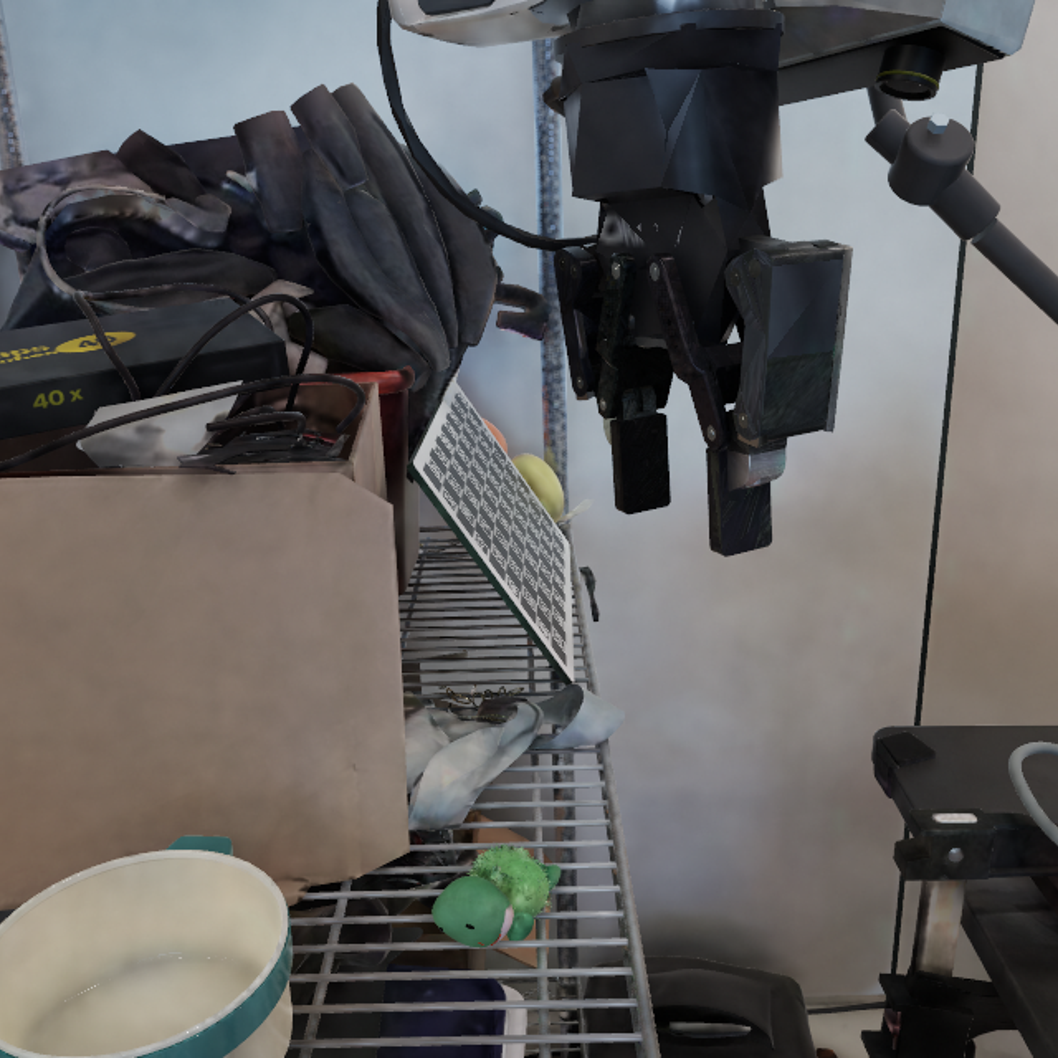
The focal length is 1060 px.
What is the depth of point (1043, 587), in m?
1.242
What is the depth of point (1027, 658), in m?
1.272
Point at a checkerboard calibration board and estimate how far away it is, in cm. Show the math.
Position in the image: (445, 462)
Endpoints: (428, 421), (571, 625)
Size in pixels = sqrt((571 - 428)^2 + (625 - 421)^2) = 249 px
Physical size: about 20.2 cm
Depth = focal length * physical size / size in pixels = 1060 * 20.2 / 249 = 86.0 cm
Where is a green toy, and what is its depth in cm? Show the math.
Position in the image: (503, 891)
Endpoints: (463, 943), (528, 852)
Size in pixels = sqrt((528 - 463)^2 + (943 - 852)^2) = 112 px
Physical size: about 5.8 cm
Depth = focal length * physical size / size in pixels = 1060 * 5.8 / 112 = 54.9 cm
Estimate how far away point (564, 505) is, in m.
1.089
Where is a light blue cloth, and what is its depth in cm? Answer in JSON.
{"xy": [471, 754], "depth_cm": 64.7}
